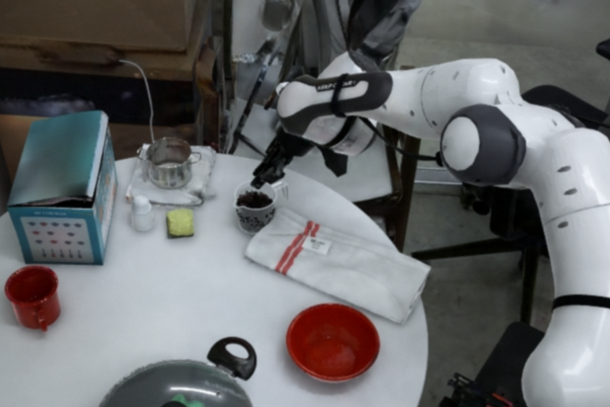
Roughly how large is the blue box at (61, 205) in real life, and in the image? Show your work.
Actual size ~ 28.8 cm
Endpoints: (60, 264), (64, 115)
Size in pixels = sqrt((64 - 60)**2 + (264 - 115)**2) = 149 px
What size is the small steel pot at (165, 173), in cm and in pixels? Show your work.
Actual size ~ 11.0 cm
Endpoints: (160, 139), (185, 184)
Size in pixels = sqrt((185 - 160)**2 + (184 - 139)**2) = 51 px
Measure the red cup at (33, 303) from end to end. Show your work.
Actual size ~ 11.4 cm
Endpoints: (29, 265), (36, 329)
Size in pixels = sqrt((36 - 29)**2 + (329 - 265)**2) = 64 px
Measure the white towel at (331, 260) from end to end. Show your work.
Actual size ~ 33.5 cm
Endpoints: (259, 230), (419, 296)
Size in pixels = sqrt((419 - 259)**2 + (296 - 230)**2) = 173 px
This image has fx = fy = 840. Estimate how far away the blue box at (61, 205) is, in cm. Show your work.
Depth = focal length * actual size / size in pixels = 840 * 28.8 / 149 = 162.4 cm
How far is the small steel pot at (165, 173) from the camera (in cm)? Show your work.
Depth = focal length * actual size / size in pixels = 840 * 11.0 / 51 = 181.2 cm
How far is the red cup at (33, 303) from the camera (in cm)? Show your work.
Depth = focal length * actual size / size in pixels = 840 * 11.4 / 64 = 149.6 cm
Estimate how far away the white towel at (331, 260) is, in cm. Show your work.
Depth = focal length * actual size / size in pixels = 840 * 33.5 / 173 = 162.7 cm
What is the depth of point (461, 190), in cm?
281.0
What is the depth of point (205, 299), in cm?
157.9
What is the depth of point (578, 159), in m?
0.991
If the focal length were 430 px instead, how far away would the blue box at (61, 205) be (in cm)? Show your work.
Depth = focal length * actual size / size in pixels = 430 * 28.8 / 149 = 83.1 cm
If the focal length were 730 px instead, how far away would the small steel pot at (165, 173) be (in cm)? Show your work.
Depth = focal length * actual size / size in pixels = 730 * 11.0 / 51 = 157.5 cm
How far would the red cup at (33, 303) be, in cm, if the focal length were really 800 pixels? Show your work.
Depth = focal length * actual size / size in pixels = 800 * 11.4 / 64 = 142.5 cm
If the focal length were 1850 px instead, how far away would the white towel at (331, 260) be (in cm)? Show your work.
Depth = focal length * actual size / size in pixels = 1850 * 33.5 / 173 = 358.2 cm
